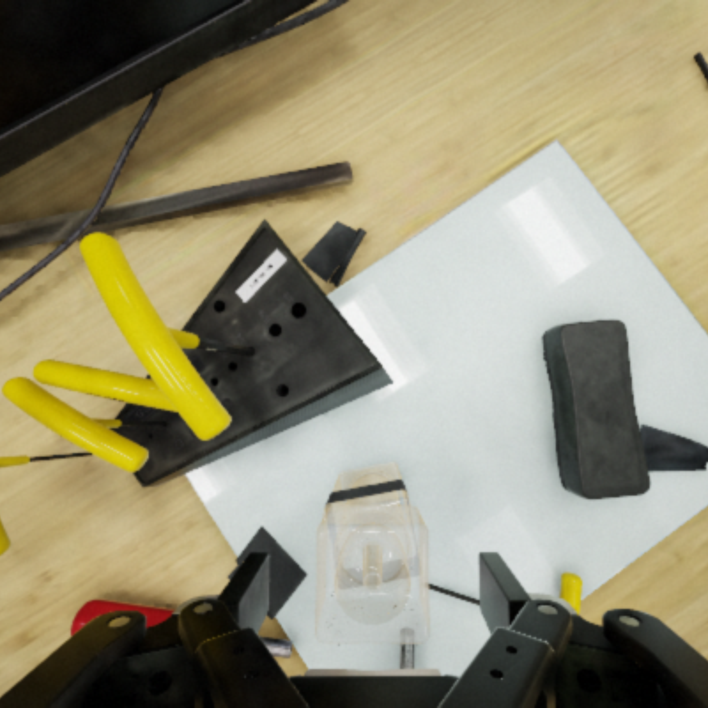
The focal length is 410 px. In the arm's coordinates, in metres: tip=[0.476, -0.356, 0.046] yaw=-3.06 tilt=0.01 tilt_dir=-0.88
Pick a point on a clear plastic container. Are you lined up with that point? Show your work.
Clear plastic container: pixel (372, 517)
Where the gripper would land: (374, 532)
Offset right in the image: about -0.001 m
Offset up in the image: about 0.015 m
Image right, in the arm's axes = (cos(yaw), sin(yaw)) = (cos(-3.06), sin(-3.06)) = (-0.997, -0.082)
Image up, in the arm's axes = (-sin(yaw), cos(yaw)) = (0.082, -0.997)
Move = offset right * image right + offset up * image up = -0.001 * (-0.997, -0.082) + 0.015 * (0.082, -0.997) = (0.002, -0.015) m
New position = tip + move = (0.476, -0.356) + (0.002, -0.015) = (0.478, -0.371) m
Distance to move = sqrt(0.002^2 + (-0.015)^2) = 0.015 m
Lined up (within 0.02 m)? 0.015 < 0.02, so yes
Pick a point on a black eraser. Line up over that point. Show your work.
Black eraser: pixel (590, 422)
Where the gripper would land: (374, 532)
Offset right in the image: about 0.153 m
Offset up in the image: about 0.049 m
Image right, in the arm's axes = (cos(yaw), sin(yaw)) = (cos(-3.06), sin(-3.06)) = (-0.997, -0.082)
Image up, in the arm's axes = (-sin(yaw), cos(yaw)) = (0.082, -0.997)
Move = offset right * image right + offset up * image up = 0.153 * (-0.997, -0.082) + 0.049 * (0.082, -0.997) = (-0.149, -0.061) m
New position = tip + move = (0.476, -0.356) + (-0.149, -0.061) = (0.327, -0.417) m
Distance to move = sqrt((-0.149)^2 + (-0.061)^2) = 0.161 m
Lined up already (within 0.02 m)? 0.161 >= 0.02, so no
